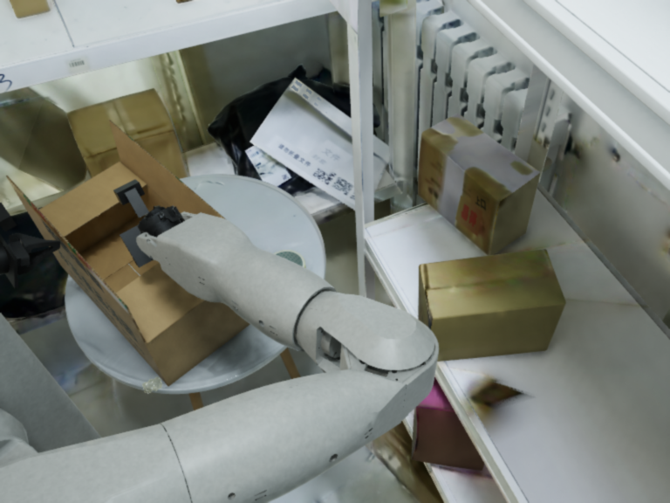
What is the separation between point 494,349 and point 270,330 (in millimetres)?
379

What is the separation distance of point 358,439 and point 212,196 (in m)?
1.045

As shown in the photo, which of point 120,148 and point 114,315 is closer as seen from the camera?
point 114,315

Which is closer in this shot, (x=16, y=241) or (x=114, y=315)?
(x=16, y=241)

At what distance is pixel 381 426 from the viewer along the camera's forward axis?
72.7 centimetres

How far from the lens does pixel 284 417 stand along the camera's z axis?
25.78 inches

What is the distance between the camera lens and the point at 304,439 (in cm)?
65.4

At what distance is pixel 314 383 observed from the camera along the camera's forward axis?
2.289 feet

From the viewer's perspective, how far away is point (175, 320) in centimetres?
119.9

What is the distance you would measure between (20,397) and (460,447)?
2.656 feet

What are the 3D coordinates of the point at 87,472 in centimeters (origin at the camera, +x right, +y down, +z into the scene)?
(-22.2, 19.9, 58.6)

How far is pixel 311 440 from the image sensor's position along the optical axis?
65.7 cm

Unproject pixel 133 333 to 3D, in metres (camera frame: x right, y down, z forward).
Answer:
(-0.372, 0.151, 1.207)

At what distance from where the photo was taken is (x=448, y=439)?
1208 mm

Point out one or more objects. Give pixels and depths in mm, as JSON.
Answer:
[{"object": "white paper envelope", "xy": [304, 139], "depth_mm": 1816}, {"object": "brown box", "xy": [481, 292], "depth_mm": 951}]

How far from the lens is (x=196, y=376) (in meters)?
1.308

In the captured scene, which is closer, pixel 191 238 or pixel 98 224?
pixel 191 238

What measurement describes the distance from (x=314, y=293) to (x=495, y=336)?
0.320 metres
